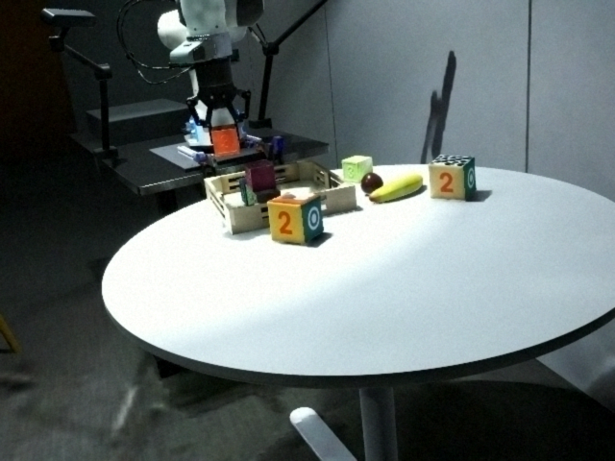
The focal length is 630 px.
> Tell me the width of the orange block at <220, 133> in the real world. Roughly is fine.
5 cm
> distance the orange block at <220, 133> and the yellow banana toy at <412, 185>
Roughly is fine.
44 cm
